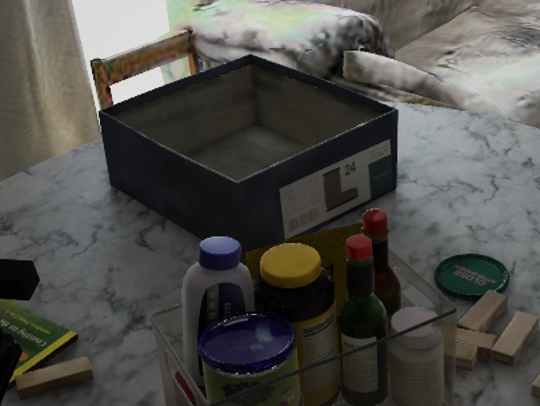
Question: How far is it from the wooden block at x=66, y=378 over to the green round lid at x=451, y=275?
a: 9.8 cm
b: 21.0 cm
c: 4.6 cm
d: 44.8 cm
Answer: d

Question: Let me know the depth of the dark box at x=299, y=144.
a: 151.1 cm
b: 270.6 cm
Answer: a

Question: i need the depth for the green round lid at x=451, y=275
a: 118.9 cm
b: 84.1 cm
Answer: a

